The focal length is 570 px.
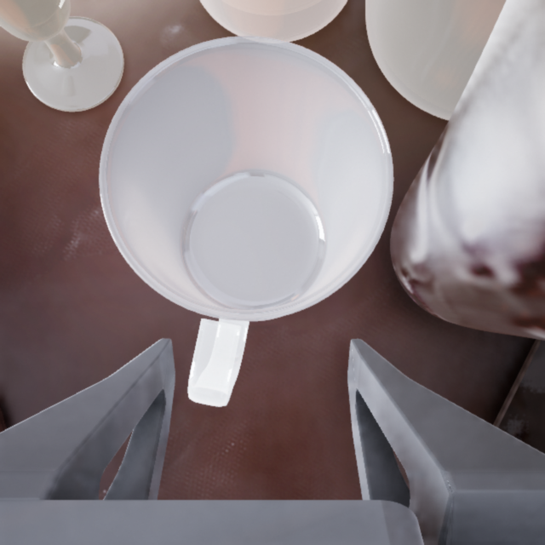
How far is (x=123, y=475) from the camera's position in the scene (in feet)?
0.441

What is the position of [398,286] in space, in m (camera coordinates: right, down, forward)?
(0.051, 0.006, 0.226)

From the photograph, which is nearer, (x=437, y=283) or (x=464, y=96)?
(x=464, y=96)

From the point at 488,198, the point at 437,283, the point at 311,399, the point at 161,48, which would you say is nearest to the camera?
the point at 488,198

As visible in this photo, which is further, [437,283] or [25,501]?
[437,283]

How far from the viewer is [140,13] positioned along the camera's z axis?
0.792ft

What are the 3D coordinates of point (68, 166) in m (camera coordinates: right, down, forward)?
(-0.084, -0.043, 0.232)

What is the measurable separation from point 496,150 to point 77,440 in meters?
0.079

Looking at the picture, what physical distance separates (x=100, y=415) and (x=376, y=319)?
0.142 m

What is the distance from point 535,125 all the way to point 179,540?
68mm

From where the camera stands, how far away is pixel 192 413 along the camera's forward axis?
8.58 inches

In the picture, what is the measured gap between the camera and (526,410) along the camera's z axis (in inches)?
8.41

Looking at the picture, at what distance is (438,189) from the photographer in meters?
0.128

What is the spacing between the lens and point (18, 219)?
228 mm

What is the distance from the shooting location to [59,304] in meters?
0.223

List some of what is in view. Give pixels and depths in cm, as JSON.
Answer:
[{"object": "small clear footed glass", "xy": [58, 64], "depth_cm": 22.8}, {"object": "small clear cup", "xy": [200, 167], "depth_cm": 20.5}]

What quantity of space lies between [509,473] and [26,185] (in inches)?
8.29

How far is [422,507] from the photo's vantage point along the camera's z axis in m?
0.091
